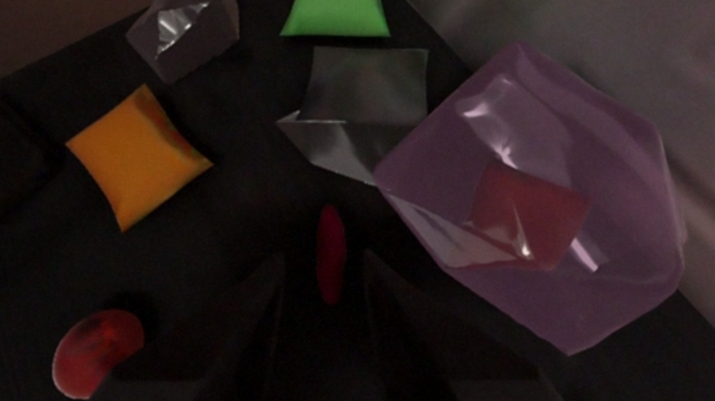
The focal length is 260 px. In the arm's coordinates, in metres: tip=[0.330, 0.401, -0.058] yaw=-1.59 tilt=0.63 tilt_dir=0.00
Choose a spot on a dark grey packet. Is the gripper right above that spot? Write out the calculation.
Dark grey packet: pixel (349, 139)
Where the gripper would land: (324, 259)
Offset right in the image ≈ 0.015 m
Offset up in the image ≈ 0.066 m
Image right, in the arm's axes = (cos(yaw), sin(yaw)) = (cos(-1.59), sin(-1.59)) = (-0.019, -1.000)
Image up, in the arm's axes = (-sin(yaw), cos(yaw)) = (1.000, -0.019)
Move = offset right * image right + offset up * image up = 0.015 * (-0.019, -1.000) + 0.066 * (1.000, -0.019) = (0.066, -0.016) m
Target = tip + move = (0.330, 0.401) + (0.066, -0.016) = (0.396, 0.385) m
Distance to move = sqrt(0.066^2 + (-0.016)^2) = 0.068 m
Lined up (within 0.02 m)? 0.068 >= 0.02, so no
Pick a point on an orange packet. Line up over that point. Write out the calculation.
Orange packet: pixel (151, 158)
Where the gripper would land: (324, 259)
Offset right in the image ≈ -0.089 m
Offset up in the image ≈ 0.050 m
Image right, in the arm's axes = (cos(yaw), sin(yaw)) = (cos(-1.59), sin(-1.59)) = (-0.019, -1.000)
Image up, in the arm's axes = (-sin(yaw), cos(yaw)) = (1.000, -0.019)
Move = offset right * image right + offset up * image up = -0.089 * (-0.019, -1.000) + 0.050 * (1.000, -0.019) = (0.052, 0.088) m
Target = tip + move = (0.330, 0.401) + (0.052, 0.088) = (0.382, 0.489) m
Distance to move = sqrt(0.052^2 + 0.088^2) = 0.102 m
Lined up before moving (within 0.02 m)? 0.102 >= 0.02, so no
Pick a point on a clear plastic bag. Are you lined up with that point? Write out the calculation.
Clear plastic bag: pixel (206, 16)
Where the gripper would land: (324, 259)
Offset right in the image ≈ -0.068 m
Offset up in the image ≈ 0.134 m
Image right, in the arm's axes = (cos(yaw), sin(yaw)) = (cos(-1.59), sin(-1.59)) = (-0.019, -1.000)
Image up, in the arm's axes = (-sin(yaw), cos(yaw)) = (1.000, -0.019)
Move = offset right * image right + offset up * image up = -0.068 * (-0.019, -1.000) + 0.134 * (1.000, -0.019) = (0.135, 0.065) m
Target = tip + move = (0.330, 0.401) + (0.135, 0.065) = (0.465, 0.466) m
Distance to move = sqrt(0.135^2 + 0.065^2) = 0.150 m
Lined up (within 0.02 m)? 0.150 >= 0.02, so no
